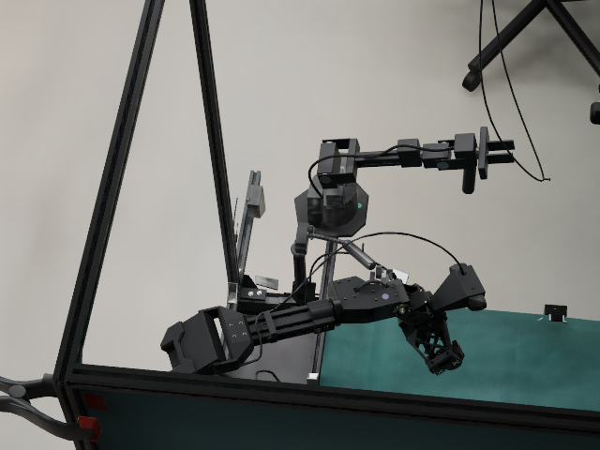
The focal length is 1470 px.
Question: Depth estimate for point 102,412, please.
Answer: Point 102,412 sits about 1.63 meters away.

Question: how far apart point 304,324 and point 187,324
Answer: Approximately 0.18 meters.

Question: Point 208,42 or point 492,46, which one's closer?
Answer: Point 208,42, I think.

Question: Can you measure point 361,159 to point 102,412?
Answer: My estimate is 1.03 meters.

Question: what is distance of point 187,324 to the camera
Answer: It's roughly 2.23 meters from the lens.

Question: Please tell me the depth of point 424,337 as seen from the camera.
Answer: It's 2.36 meters away.

